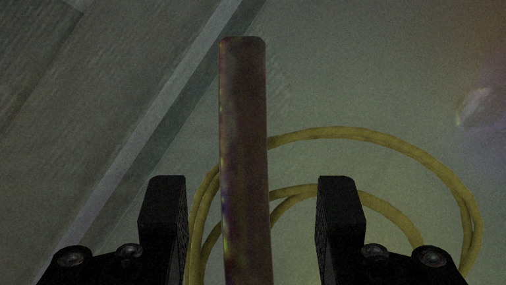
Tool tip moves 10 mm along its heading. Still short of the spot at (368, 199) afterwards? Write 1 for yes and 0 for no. 1
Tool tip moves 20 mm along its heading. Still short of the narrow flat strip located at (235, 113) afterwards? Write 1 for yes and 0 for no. 1
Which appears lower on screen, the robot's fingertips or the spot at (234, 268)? the spot at (234, 268)
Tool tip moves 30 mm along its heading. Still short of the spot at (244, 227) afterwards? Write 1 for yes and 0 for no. 0
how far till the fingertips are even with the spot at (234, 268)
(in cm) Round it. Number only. 1
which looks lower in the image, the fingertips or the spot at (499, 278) the spot at (499, 278)
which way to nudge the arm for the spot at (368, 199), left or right right
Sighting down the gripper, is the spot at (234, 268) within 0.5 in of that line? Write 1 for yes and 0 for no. 0
